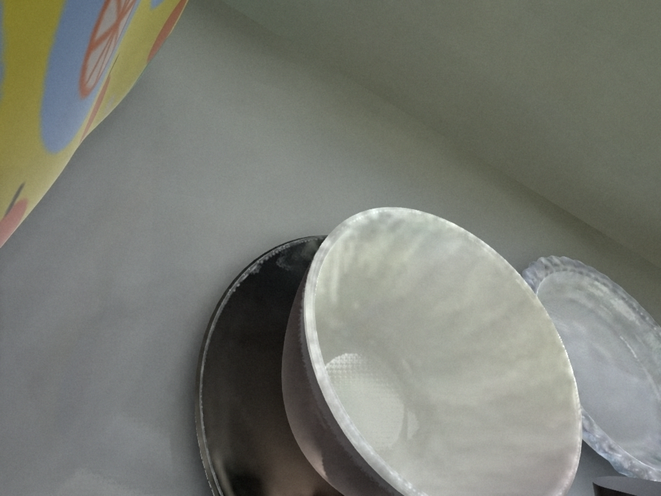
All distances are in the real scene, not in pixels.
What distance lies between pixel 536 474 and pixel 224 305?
0.399ft

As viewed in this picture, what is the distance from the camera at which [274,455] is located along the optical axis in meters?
0.160

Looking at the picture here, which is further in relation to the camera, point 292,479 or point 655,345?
point 655,345

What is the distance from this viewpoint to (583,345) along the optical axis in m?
0.291

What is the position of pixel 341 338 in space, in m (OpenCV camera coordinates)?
(0.005, 0.041, 0.199)

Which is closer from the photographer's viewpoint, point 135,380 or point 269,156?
point 135,380

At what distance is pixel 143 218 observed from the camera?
205mm

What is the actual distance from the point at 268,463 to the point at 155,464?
0.039 meters

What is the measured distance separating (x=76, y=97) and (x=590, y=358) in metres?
0.312

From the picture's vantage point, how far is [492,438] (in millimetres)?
167

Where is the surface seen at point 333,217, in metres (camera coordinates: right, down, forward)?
(0.002, -0.018, 0.261)

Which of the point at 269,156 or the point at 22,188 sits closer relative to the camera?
the point at 22,188

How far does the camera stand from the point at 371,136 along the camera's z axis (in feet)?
1.077

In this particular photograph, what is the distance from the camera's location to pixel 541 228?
1.195 feet

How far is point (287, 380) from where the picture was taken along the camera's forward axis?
13.6 centimetres

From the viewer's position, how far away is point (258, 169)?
25.6cm

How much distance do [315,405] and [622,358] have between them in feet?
0.912
